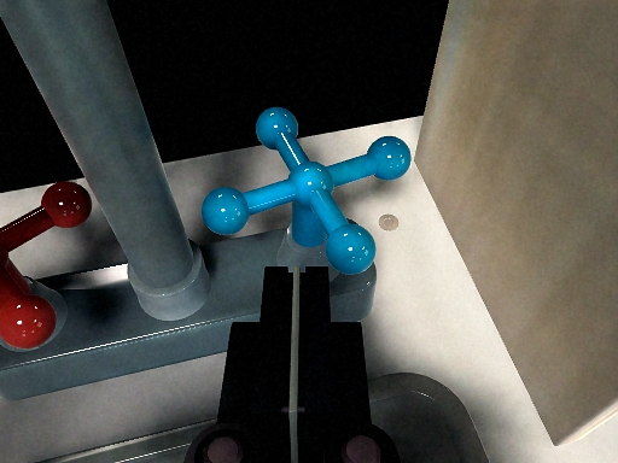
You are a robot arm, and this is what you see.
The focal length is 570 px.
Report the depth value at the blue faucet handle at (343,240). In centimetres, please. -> 13.7 cm
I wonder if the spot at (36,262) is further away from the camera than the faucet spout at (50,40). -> yes
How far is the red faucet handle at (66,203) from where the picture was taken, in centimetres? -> 14.8 cm
